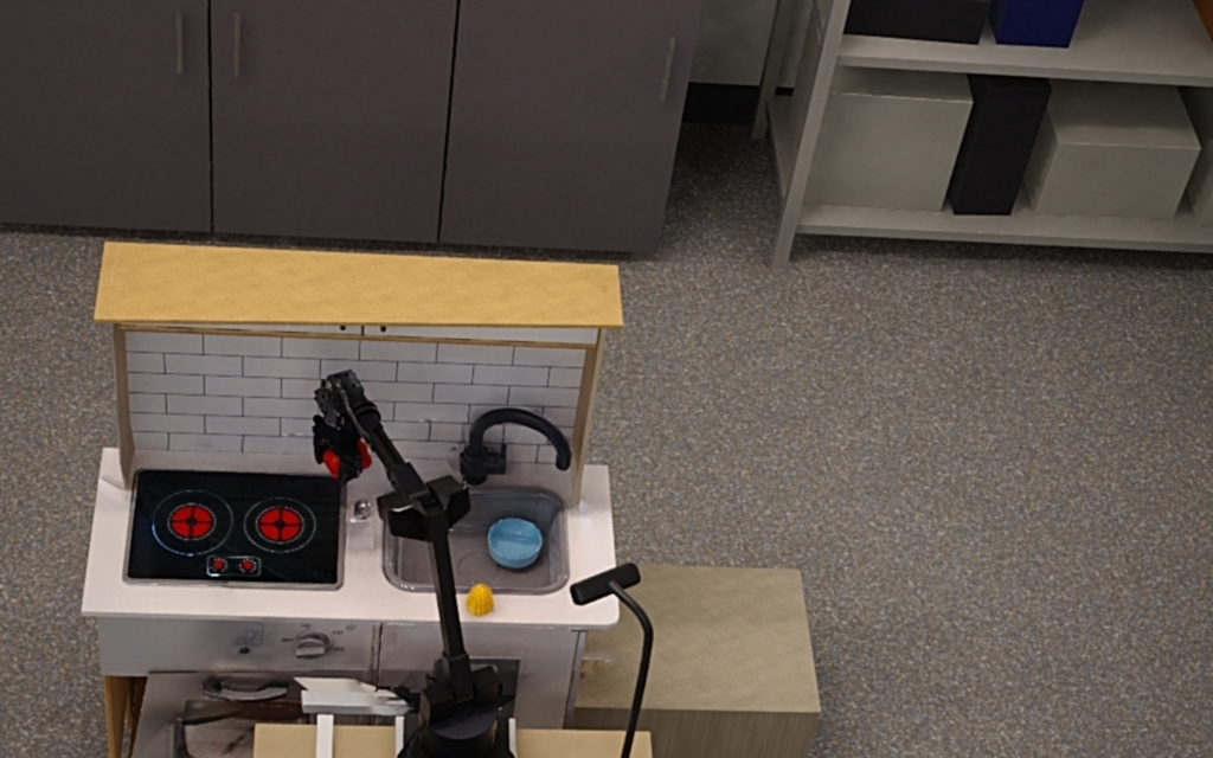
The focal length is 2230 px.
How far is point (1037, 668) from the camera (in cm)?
382.5
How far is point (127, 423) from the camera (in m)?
3.125
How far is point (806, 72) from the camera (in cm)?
444.6
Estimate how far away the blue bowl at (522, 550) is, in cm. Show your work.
True size: about 7.7 cm
Opposite edges: (488, 542), (541, 542)
Size in the image = 541 - 488 = 53 px
Depth = focal length * true size / size in the image = 2230 * 7.7 / 53 = 324.0 cm
